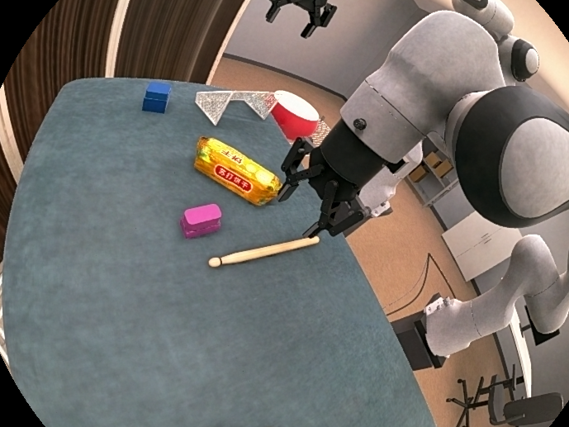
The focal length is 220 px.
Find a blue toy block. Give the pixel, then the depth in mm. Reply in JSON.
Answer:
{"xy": [158, 93], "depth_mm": 429}

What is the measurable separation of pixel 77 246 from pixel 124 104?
39.7cm

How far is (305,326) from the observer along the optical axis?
347mm

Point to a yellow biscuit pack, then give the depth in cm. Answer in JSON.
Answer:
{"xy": [252, 185], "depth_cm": 42.0}

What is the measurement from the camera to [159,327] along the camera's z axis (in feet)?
0.791

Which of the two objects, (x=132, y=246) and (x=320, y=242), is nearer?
(x=132, y=246)

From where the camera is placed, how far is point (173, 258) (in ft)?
1.014

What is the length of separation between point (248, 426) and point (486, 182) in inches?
14.65

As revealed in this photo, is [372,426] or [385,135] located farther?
[372,426]

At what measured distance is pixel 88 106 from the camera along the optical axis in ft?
1.198

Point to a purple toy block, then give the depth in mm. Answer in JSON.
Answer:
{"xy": [193, 225], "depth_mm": 319}

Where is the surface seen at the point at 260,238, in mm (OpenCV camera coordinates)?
(-45, 46, 413)

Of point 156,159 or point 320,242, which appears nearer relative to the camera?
point 156,159

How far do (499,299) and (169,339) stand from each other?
2.128ft

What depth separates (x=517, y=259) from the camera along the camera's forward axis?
0.294m

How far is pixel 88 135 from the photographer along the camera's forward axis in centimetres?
33.2

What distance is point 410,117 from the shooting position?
0.166m

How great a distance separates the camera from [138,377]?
0.607ft

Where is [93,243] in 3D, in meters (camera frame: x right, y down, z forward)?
(-0.288, 0.041, 0.250)

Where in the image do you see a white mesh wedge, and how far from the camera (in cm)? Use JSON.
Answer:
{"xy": [201, 93], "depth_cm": 53.7}
